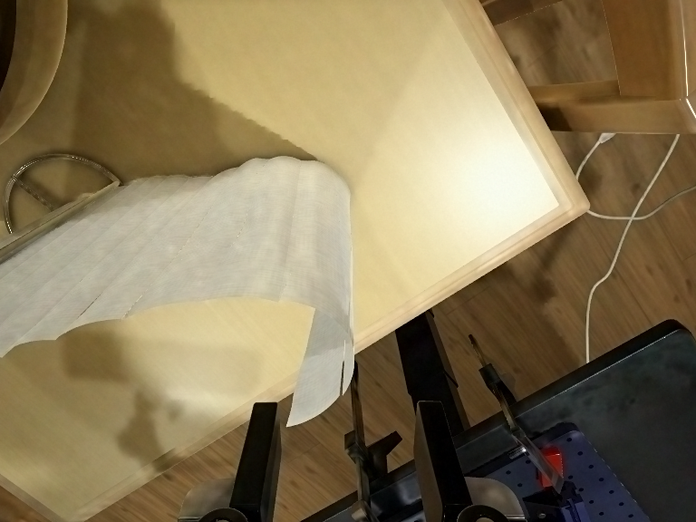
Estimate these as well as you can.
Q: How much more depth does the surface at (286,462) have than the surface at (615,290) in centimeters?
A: 24.9 cm
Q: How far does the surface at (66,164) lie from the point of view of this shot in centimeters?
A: 41.8 cm
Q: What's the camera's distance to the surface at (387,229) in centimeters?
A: 45.0 cm
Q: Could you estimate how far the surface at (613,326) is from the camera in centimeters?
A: 141.3 cm
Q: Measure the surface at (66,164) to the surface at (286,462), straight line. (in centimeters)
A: 143.1 cm
